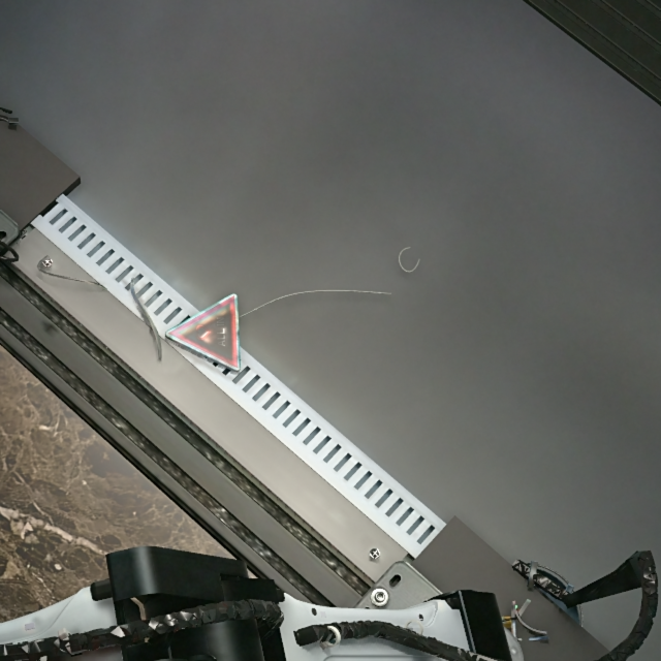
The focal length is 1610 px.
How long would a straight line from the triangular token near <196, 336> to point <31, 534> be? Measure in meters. 0.21
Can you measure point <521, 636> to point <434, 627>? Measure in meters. 0.21
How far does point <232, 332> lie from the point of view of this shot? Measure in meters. 1.32
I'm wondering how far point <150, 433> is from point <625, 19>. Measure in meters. 0.59
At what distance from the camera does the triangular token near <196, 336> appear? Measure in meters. 1.32
